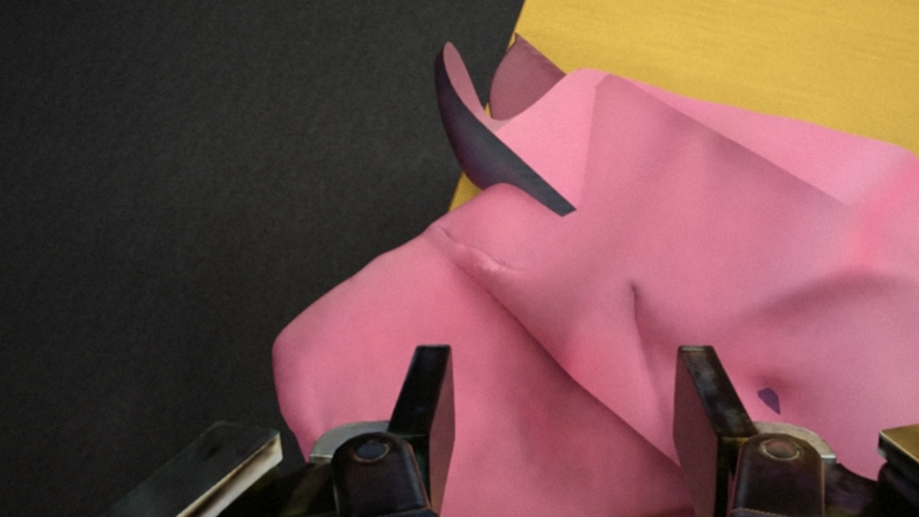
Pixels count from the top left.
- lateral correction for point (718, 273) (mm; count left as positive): -42
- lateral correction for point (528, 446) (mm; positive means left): 7
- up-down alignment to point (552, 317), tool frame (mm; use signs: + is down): 11
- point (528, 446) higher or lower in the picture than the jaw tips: lower
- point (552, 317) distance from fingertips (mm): 64
